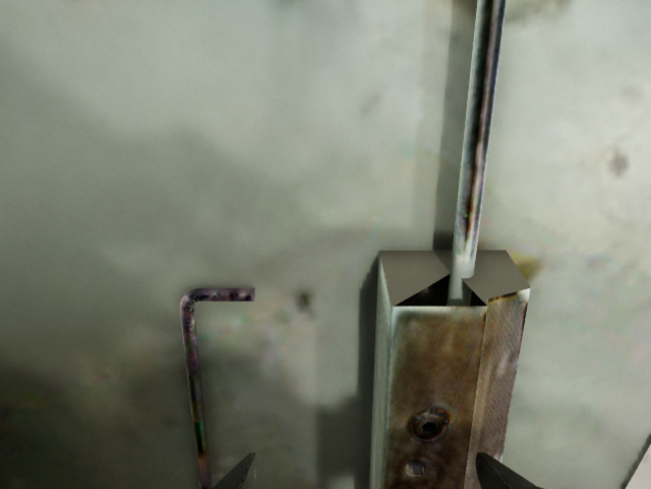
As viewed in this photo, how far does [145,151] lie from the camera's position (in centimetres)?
19.3

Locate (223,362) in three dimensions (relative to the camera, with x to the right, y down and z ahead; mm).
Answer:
(-40, 46, 229)

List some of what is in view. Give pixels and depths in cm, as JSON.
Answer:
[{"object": "rusty perforated metal bar", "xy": [418, 379], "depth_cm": 18.4}, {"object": "black hex key", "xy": [241, 294], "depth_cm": 21.0}]

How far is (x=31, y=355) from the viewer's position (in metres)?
0.227

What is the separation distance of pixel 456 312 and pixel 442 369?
0.021 metres

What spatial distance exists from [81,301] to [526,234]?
0.164 metres

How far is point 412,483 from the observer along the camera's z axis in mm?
202

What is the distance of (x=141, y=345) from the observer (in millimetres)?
225

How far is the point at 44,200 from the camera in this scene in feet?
0.657

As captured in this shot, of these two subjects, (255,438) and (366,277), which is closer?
(366,277)

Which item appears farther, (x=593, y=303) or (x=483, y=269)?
(x=593, y=303)

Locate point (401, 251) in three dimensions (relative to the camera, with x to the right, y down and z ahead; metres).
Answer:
(0.027, 0.002, 0.208)

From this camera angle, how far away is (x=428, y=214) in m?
0.203

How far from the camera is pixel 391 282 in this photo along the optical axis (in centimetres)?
18.6

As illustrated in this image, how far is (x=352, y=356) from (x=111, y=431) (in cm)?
10.7

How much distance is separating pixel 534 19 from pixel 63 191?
163 mm

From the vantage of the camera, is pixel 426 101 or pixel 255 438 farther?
pixel 255 438

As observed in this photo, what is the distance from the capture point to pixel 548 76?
18.4 cm
